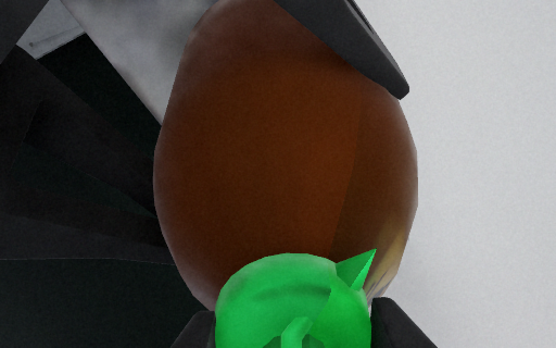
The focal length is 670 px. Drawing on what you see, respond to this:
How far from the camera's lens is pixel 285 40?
14.7 centimetres

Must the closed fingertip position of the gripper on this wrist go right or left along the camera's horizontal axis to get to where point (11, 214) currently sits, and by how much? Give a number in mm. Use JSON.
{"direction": "left", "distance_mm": 55}

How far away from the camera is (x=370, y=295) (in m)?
0.126

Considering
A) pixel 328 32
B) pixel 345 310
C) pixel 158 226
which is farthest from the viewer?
pixel 158 226

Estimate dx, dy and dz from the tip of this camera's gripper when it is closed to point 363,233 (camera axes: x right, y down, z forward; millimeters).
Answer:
(13, -16, 8)

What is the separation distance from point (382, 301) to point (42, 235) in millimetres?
75

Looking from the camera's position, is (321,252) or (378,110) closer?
(321,252)

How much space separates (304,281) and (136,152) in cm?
8.8

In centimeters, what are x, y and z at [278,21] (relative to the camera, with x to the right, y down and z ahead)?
(0.0, -3.6, 15.9)

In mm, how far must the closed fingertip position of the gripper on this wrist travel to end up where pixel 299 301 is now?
11

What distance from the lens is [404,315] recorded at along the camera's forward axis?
0.323ft

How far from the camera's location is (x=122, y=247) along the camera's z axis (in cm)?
15.2

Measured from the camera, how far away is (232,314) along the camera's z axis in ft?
0.347

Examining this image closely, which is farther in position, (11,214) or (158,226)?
(158,226)

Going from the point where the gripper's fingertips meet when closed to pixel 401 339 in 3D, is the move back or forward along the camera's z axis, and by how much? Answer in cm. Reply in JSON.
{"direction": "back", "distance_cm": 2.2}

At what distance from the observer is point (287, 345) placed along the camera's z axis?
0.102 m

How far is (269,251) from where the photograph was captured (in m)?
0.114

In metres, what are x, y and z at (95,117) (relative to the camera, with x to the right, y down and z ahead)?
(-0.049, -0.015, 0.178)

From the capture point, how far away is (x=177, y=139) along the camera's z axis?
0.137m

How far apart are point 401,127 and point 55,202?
0.248ft

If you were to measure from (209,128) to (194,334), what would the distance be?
45 mm

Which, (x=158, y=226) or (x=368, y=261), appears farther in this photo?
(x=158, y=226)

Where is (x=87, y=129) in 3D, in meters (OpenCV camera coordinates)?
(-0.049, -0.011, 0.172)

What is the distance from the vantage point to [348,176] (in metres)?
0.122

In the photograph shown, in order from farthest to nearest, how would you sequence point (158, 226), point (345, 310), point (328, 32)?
point (158, 226) → point (328, 32) → point (345, 310)

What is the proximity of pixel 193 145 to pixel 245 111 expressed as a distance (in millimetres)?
12
